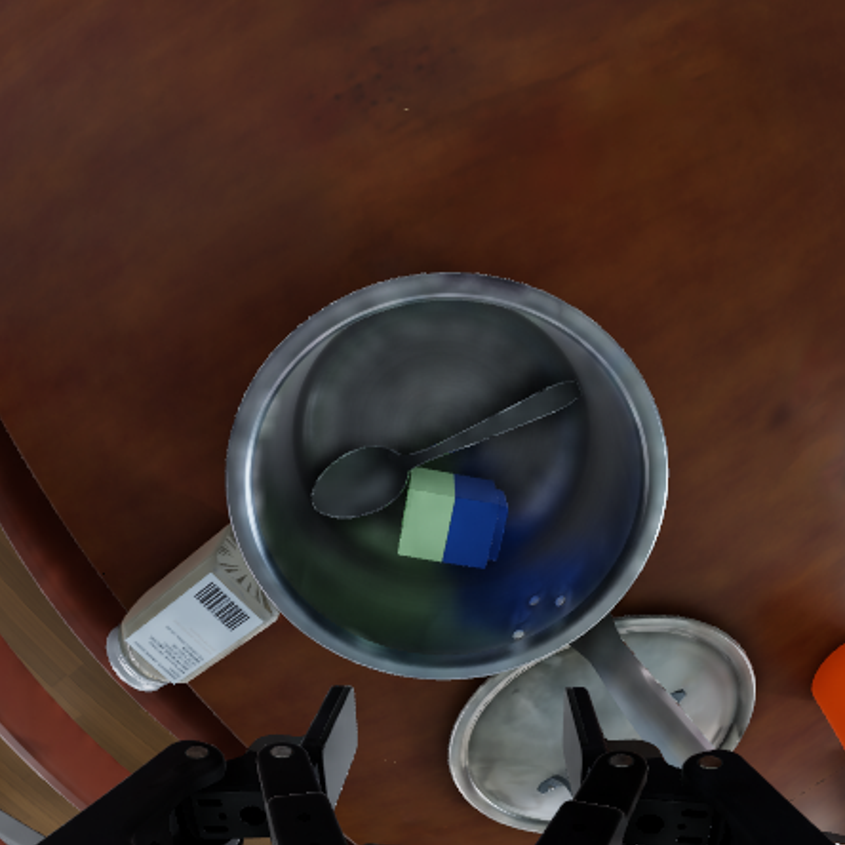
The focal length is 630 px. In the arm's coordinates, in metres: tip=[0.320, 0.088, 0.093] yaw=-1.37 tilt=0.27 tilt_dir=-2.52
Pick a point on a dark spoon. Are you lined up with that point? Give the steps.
Dark spoon: pixel (358, 495)
Where the gripper would land: (442, 550)
Gap right in the picture ~ -0.036 m
Gap up in the picture ~ 0.017 m
Picture right, in the arm's axes = (cos(yaw), sin(yaw)) = (cos(-1.37), sin(-1.37)) = (0.199, -0.980)
Picture up, in the arm's axes = (-sin(yaw), cos(yaw)) = (0.980, 0.199)
Move = gap right * picture right + gap up * picture up = -0.036 * (0.199, -0.980) + 0.017 * (0.980, 0.199) = (0.009, 0.039) m
Goal = tip + move = (0.320, 0.088) + (0.009, 0.039) = (0.329, 0.127) m
Length of the move = sqrt(0.009**2 + 0.039**2) = 0.040 m
Lined up (within 0.02 m)? 0.040 >= 0.02, so no
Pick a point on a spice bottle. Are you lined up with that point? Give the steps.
Spice bottle: pixel (179, 636)
Where the gripper would land: (442, 550)
Gap right in the picture ~ -0.125 m
Gap up in the picture ~ -0.045 m
Picture right, in the arm's axes = (cos(yaw), sin(yaw)) = (cos(-1.37), sin(-1.37)) = (0.199, -0.980)
Picture up, in the arm's axes = (-sin(yaw), cos(yaw)) = (0.980, 0.199)
Move = gap right * picture right + gap up * picture up = -0.125 * (0.199, -0.980) + (-0.045) * (0.980, 0.199) = (-0.069, 0.114) m
Goal = tip + move = (0.320, 0.088) + (-0.069, 0.114) = (0.251, 0.202) m
Length of the move = sqrt((-0.069)**2 + 0.114**2) = 0.133 m
Lined up (within 0.02 m)? 0.133 >= 0.02, so no
